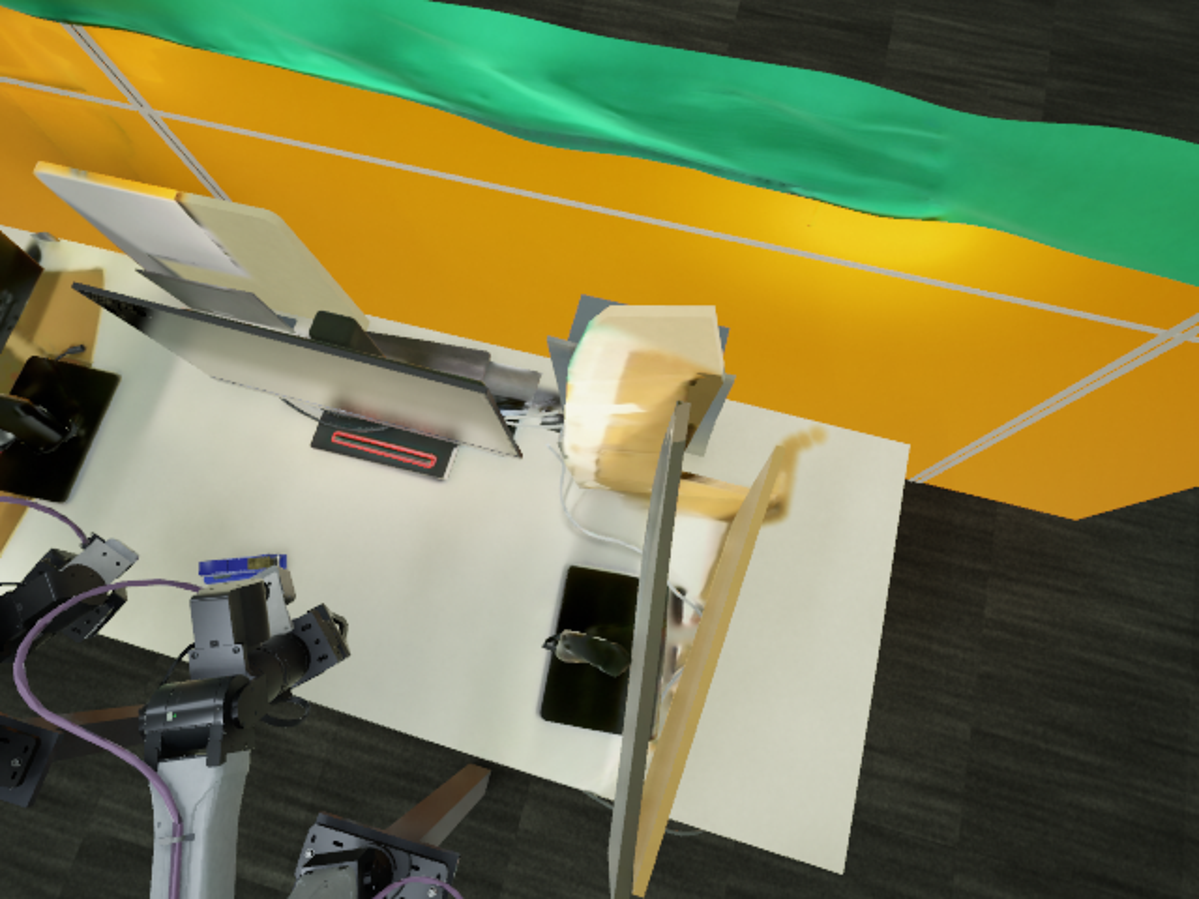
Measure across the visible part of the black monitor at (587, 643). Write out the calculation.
Actual size: about 17.9 cm
Opposite edges: (545, 639), (665, 651)
Size in pixels = sqrt((665 - 545)^2 + (651 - 639)^2) = 121 px
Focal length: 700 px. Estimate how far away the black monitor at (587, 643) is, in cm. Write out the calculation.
Distance = focal length * actual size / size in pixels = 700 * 17.9 / 121 = 103.6 cm
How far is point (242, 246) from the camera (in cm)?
101.6
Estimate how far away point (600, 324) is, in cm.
66.8
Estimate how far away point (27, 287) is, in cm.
109.7
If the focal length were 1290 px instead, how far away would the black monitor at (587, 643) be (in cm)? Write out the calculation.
Distance = focal length * actual size / size in pixels = 1290 * 17.9 / 121 = 190.8 cm
